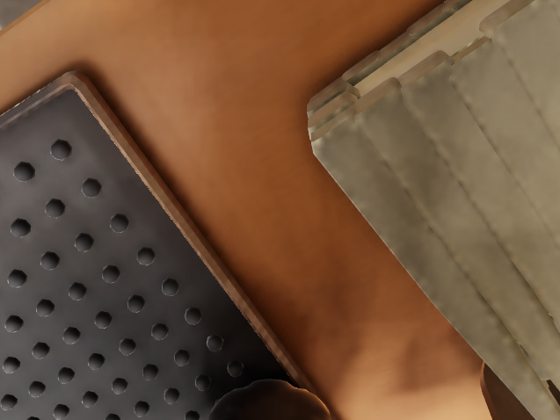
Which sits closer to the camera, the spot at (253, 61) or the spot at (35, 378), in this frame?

The spot at (253, 61)

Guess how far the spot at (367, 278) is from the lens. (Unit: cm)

11.5 cm

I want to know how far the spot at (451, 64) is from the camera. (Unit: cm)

6.8 cm

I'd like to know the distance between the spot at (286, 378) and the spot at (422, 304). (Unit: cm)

3.3 cm

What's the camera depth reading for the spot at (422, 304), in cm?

11.8 cm

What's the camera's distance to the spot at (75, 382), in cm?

12.3 cm

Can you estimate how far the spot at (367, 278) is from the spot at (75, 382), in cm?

6.6 cm

